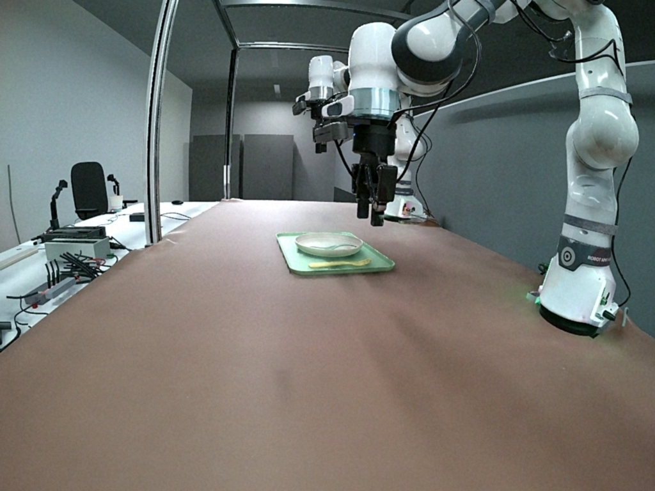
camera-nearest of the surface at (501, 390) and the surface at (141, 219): the surface at (501, 390)
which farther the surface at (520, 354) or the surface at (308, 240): the surface at (308, 240)
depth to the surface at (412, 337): 0.410 m
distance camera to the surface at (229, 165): 1.864 m
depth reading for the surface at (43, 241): 0.763 m
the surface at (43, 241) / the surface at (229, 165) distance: 1.309 m
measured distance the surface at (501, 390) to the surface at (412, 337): 0.159 m
